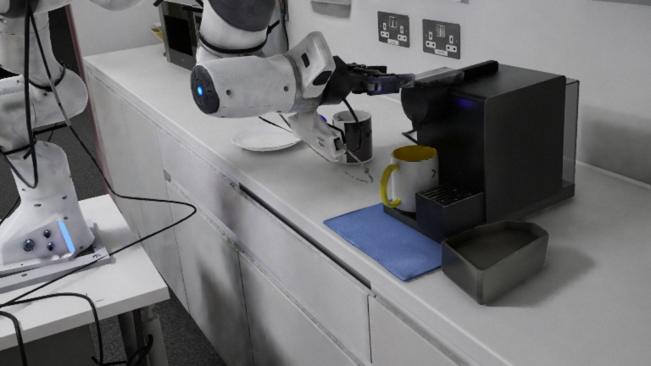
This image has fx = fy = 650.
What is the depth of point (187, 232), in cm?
204.7
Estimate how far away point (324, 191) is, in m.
1.325
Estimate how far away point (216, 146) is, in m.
1.627
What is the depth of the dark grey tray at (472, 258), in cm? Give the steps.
Actual span ≈ 11.0 cm
Edge pixels: (478, 226), (516, 284)
Apparent span = sqrt((516 - 478)^2 + (284 - 226)^2) = 69 px
Distance = focal length * actual span / apparent span = 650 * 11.0 / 69 = 103.6 cm
